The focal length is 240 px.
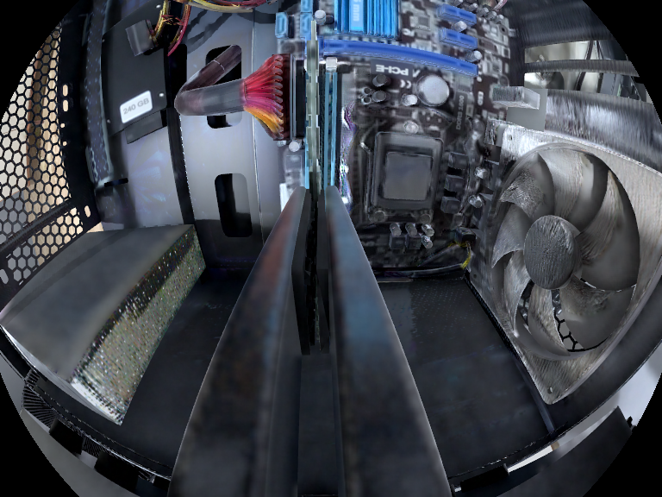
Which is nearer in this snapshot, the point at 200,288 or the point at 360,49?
the point at 360,49

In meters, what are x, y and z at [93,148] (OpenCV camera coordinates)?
(-0.216, -0.090, 0.132)

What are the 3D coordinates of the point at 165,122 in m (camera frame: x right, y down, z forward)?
(-0.119, -0.091, 0.131)

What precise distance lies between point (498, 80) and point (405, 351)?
208mm

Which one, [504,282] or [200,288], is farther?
[200,288]

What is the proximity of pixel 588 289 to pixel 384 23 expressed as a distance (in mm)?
178

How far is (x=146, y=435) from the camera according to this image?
0.081 meters

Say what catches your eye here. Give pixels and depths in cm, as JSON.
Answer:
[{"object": "main power plug", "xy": [276, 92], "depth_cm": 10.0}]

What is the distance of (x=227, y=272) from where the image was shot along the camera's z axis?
20.9 cm

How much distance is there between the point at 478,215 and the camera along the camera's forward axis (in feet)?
0.552

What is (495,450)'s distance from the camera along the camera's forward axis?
3.12 inches

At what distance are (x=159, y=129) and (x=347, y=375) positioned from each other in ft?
0.652

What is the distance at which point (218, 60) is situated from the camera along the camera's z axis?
0.378ft

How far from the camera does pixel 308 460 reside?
88 mm

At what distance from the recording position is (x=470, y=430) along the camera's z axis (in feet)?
0.311

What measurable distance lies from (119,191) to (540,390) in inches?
13.27

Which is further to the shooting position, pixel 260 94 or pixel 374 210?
pixel 374 210

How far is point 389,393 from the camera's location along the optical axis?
2.0 cm
